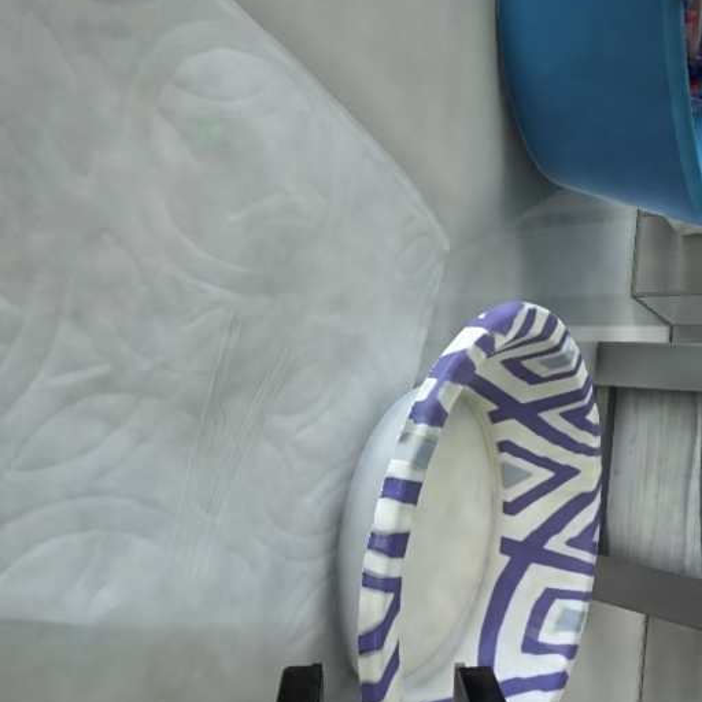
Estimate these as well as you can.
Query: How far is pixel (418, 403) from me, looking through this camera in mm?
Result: 134 millimeters
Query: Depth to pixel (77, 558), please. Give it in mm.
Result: 105 millimeters
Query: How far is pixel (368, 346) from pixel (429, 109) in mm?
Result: 85 millimeters
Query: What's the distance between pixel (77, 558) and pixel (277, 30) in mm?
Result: 125 millimeters
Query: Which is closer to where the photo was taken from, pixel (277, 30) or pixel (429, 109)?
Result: pixel (277, 30)
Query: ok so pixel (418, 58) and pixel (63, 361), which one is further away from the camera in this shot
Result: pixel (418, 58)
